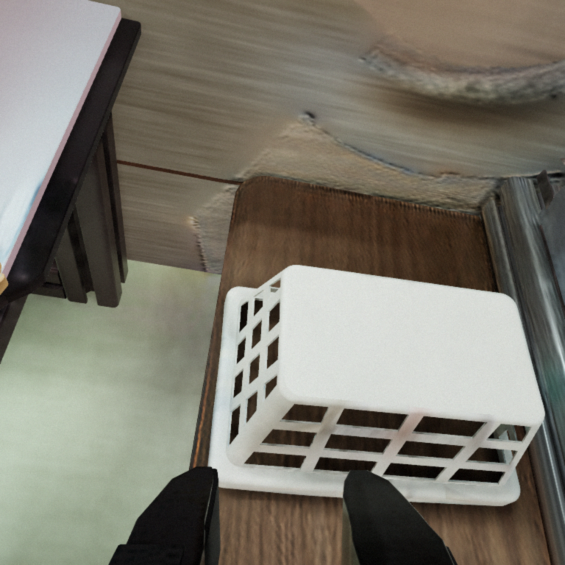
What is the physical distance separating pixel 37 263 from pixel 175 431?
22.4 cm

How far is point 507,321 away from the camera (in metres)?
0.22

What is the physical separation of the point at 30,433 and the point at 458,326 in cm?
28.8

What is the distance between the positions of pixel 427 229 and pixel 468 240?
0.03 meters

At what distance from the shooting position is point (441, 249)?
0.33 m

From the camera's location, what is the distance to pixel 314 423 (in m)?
0.20

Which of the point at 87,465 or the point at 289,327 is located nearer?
the point at 289,327

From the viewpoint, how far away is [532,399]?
0.666ft

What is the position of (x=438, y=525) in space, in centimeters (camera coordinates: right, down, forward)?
(7.2, 11.2, 23.3)

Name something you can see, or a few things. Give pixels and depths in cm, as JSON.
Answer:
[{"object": "white plastic basket", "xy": [462, 355], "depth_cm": 20.8}]

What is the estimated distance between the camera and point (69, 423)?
35.0cm

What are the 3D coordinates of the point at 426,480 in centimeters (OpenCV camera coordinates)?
(6.5, 9.0, 22.9)

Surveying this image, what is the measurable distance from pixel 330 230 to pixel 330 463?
142 mm

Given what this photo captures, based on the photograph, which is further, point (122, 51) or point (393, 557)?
point (122, 51)

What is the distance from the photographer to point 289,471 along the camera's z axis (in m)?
0.22

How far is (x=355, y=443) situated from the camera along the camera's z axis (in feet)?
0.81

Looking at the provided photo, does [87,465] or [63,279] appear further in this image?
[63,279]

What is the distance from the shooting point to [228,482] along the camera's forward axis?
216 millimetres
